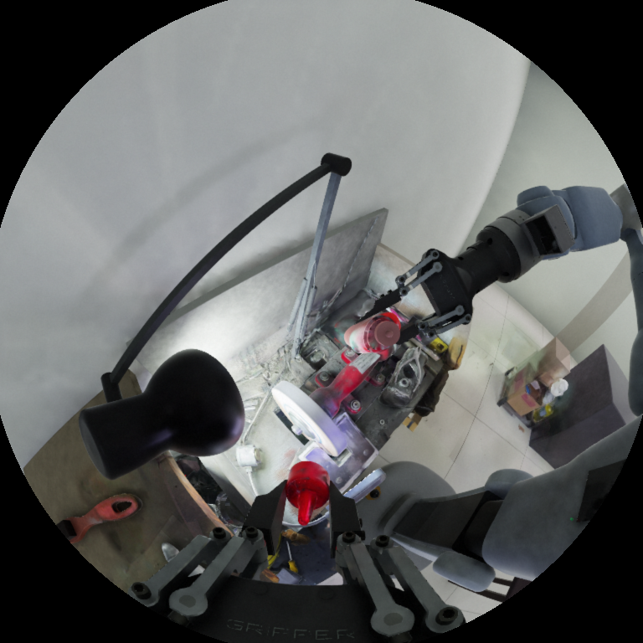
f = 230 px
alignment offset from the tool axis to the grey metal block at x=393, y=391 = Right by 136 millimeters and up by 19 millimeters.
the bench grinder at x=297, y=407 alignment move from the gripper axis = Left by 21 millimeters and up by 19 millimeters.
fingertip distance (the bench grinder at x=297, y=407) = 152 millimeters.
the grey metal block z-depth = 379 millimeters.
